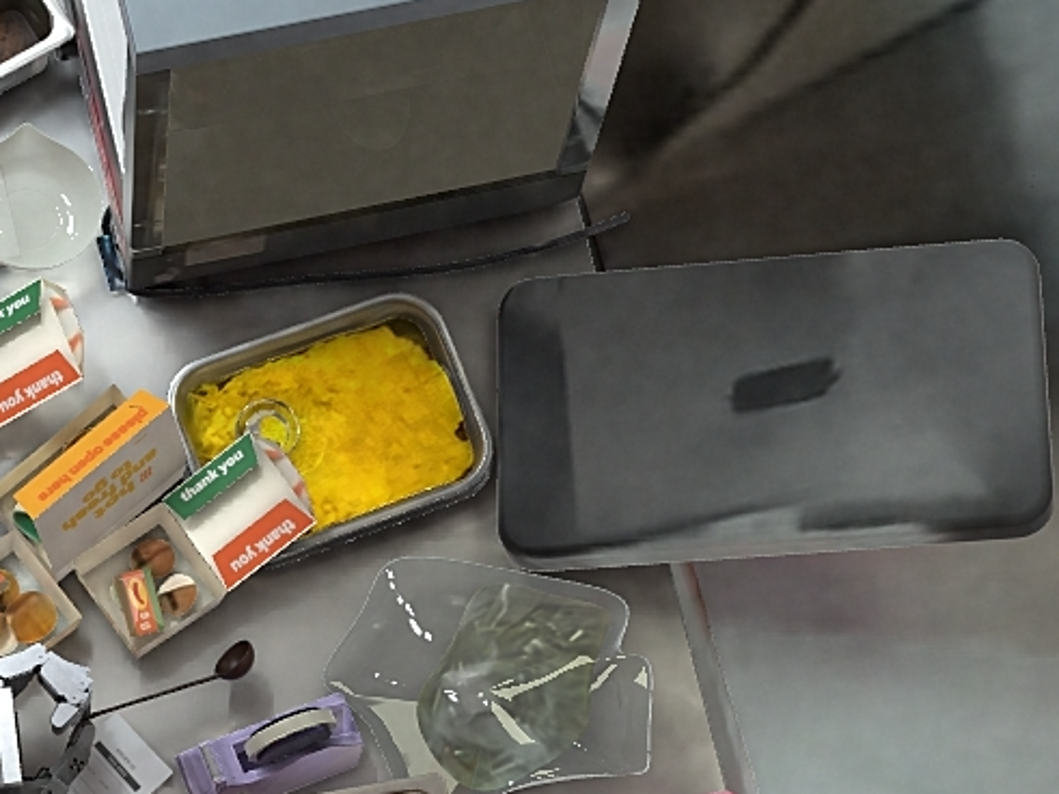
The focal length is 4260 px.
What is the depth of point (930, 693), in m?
4.21
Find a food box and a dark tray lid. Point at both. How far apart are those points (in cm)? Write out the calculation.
Food box: at (44, 344), depth ~ 416.6 cm
Dark tray lid: at (719, 359), depth ~ 418.6 cm
Gap in the image plane ~ 66.3 cm
Depth gap = 418.6 - 416.6 = 2.0 cm
Distance = sqrt(gap in the image plane**2 + depth gap**2) = sqrt(66.3**2 + 2.0**2) = 66.3 cm
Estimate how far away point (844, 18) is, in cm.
443.9
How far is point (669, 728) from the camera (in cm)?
417.2
